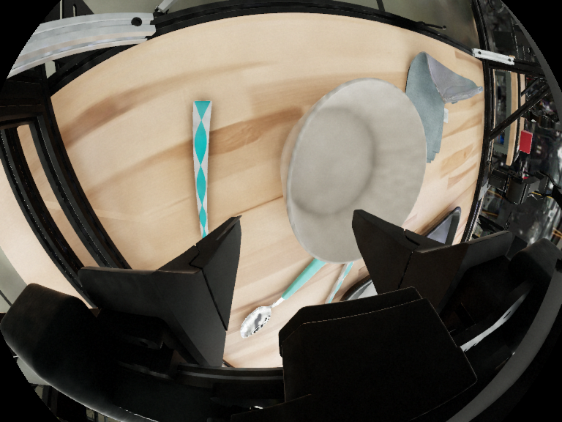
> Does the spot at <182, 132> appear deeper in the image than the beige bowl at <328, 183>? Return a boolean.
False
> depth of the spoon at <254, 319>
~270 mm
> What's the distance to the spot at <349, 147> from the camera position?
~213 mm
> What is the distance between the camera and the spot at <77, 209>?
~116 mm
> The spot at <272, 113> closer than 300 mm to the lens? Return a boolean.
True
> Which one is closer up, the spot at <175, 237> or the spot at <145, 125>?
The spot at <145, 125>
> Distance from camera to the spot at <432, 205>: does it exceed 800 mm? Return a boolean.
False
